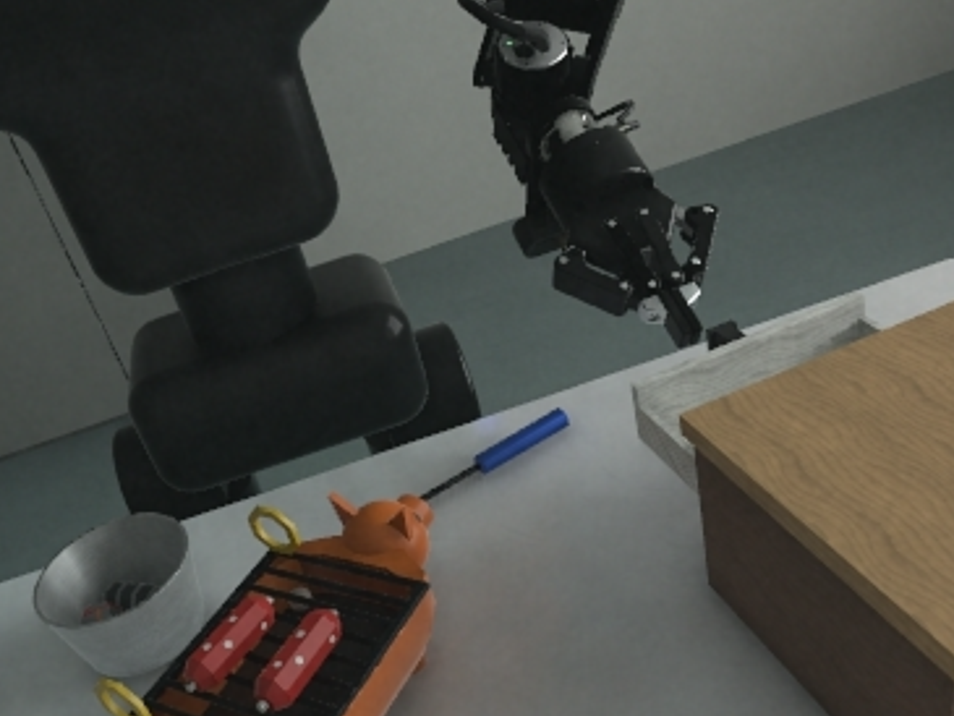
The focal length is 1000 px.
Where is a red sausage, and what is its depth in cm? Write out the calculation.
Pixel: (205, 665)
Edges: (186, 689), (271, 598)
Apparent size = sqrt((271 - 186)^2 + (689 - 598)^2) = 125 px
Actual size ≈ 7.1 cm
Depth = focal length * actual size / apparent size = 1000 * 7.1 / 125 = 56.8 cm
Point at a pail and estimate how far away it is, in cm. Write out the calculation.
Pixel: (165, 542)
Edges: (73, 647), (187, 533)
Apparent size = sqrt((187 - 73)^2 + (647 - 533)^2) = 161 px
Actual size ≈ 10.5 cm
Depth = focal length * actual size / apparent size = 1000 * 10.5 / 161 = 65.2 cm
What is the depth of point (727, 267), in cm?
236.5
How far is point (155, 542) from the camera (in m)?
0.728
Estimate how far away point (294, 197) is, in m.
0.795
